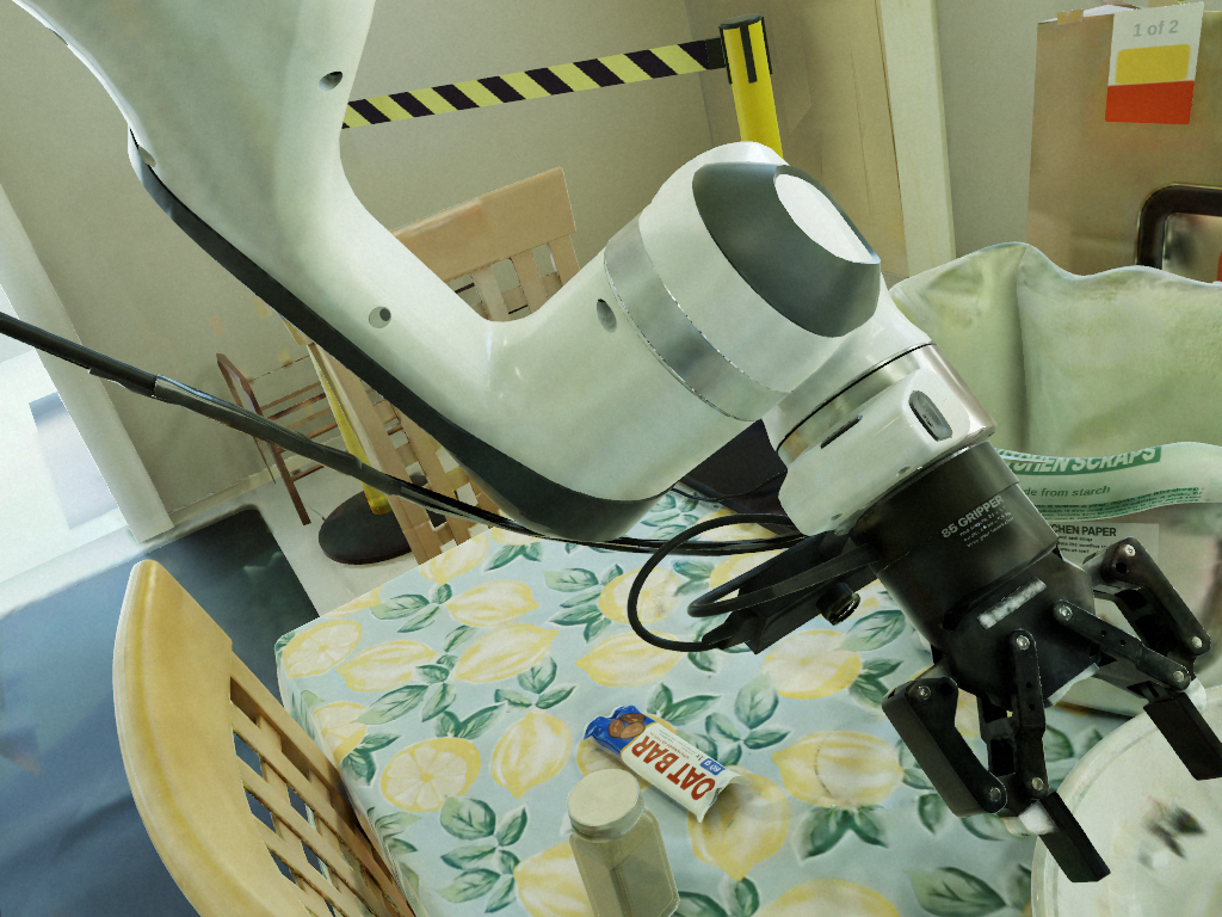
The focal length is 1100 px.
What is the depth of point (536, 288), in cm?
150.8
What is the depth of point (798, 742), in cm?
77.1
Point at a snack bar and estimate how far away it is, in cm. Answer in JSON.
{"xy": [674, 770], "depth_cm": 75.7}
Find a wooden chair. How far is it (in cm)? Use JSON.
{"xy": [176, 757], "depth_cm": 62.9}
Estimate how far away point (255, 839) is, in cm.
63.5
